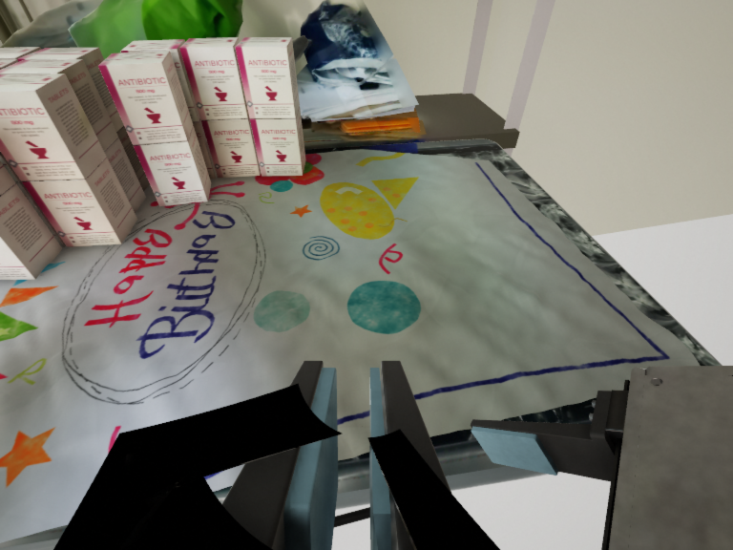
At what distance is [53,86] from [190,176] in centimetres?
17.2

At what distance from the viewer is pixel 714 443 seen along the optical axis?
136 mm

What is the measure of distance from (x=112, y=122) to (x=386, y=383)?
1.987 ft

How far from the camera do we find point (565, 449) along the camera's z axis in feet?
0.600

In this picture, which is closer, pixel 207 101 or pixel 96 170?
pixel 96 170

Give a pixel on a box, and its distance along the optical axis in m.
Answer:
(52, 112), 0.376 m

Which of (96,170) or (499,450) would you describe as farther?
(96,170)

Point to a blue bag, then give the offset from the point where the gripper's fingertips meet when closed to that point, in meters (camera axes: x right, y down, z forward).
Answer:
(354, 52), offset (-0.020, -0.473, 0.652)

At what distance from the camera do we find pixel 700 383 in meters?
0.156

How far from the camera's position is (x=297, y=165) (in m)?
0.608

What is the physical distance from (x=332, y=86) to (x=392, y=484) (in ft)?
2.667

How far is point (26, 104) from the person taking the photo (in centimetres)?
36.3

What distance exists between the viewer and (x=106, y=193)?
1.499ft

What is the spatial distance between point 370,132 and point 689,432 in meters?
0.713

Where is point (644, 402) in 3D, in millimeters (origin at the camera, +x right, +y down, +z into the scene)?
(122, 56, 163)

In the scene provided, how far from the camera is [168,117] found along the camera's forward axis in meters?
0.473

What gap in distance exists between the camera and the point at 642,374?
174mm

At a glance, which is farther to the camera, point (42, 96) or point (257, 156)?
point (257, 156)

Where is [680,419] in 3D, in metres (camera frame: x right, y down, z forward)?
(0.126, 0.058, 0.149)
